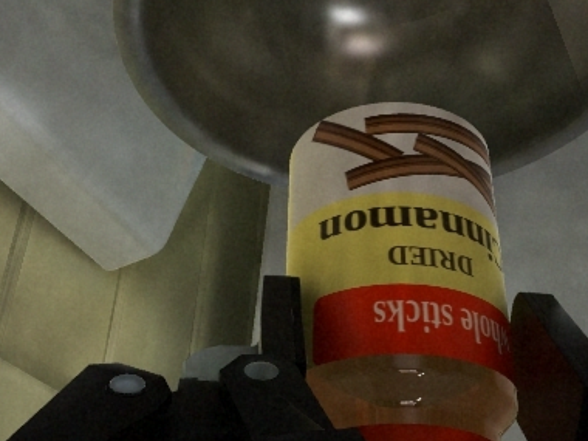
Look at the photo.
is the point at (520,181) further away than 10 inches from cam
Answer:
yes
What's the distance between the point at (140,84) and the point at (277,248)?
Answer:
209 millimetres
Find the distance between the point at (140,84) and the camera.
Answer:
294 millimetres
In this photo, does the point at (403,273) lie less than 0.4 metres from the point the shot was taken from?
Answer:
yes
